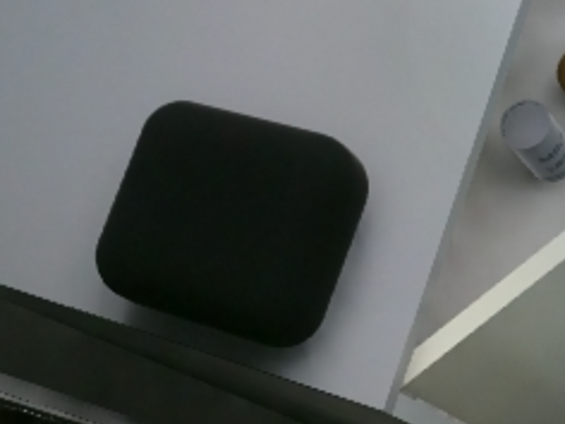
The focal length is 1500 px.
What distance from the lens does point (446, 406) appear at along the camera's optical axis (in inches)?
47.61

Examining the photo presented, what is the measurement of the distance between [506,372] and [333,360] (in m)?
0.163

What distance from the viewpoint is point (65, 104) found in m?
1.337

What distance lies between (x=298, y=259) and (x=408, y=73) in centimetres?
19.7

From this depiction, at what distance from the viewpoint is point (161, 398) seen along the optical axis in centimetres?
196.7

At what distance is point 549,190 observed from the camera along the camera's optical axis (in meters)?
1.466

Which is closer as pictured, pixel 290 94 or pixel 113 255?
pixel 113 255

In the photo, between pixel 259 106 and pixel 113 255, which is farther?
pixel 259 106

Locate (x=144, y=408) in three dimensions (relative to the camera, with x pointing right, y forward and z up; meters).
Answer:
(-0.176, 1.940, -0.252)

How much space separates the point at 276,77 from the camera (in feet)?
4.099

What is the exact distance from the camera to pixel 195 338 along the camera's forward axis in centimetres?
120.7

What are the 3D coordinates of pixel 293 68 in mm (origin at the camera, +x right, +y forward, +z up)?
(9, 1245, 118)

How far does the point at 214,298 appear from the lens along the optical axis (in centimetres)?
110.9

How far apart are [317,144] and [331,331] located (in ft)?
0.485

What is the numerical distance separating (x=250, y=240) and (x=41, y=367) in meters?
0.707

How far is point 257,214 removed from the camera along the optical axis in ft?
3.640

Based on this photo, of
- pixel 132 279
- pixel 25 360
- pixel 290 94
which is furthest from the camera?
pixel 25 360
